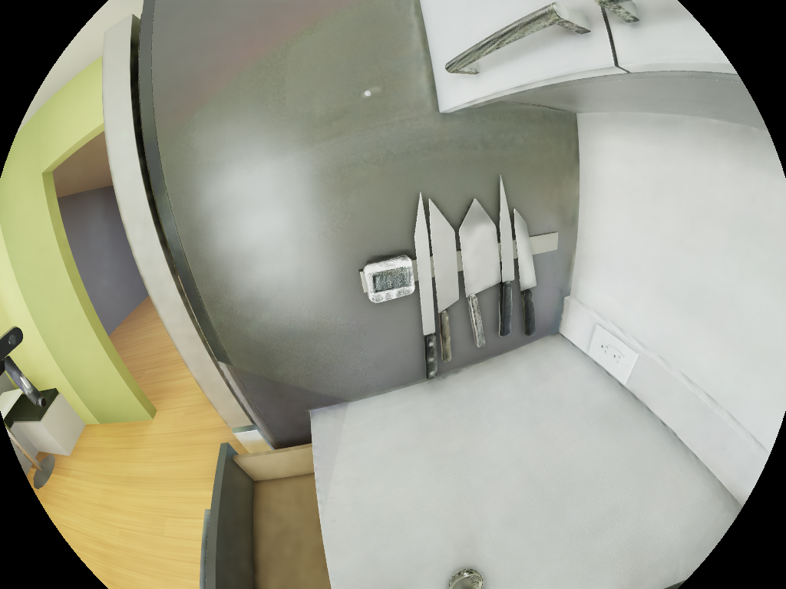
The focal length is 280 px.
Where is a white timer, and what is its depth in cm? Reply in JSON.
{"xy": [397, 284], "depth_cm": 43.3}
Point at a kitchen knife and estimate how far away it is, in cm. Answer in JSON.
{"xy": [424, 281], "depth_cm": 46.2}
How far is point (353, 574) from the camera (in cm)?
24.3
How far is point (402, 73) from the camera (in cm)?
32.4
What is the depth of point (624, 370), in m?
0.428
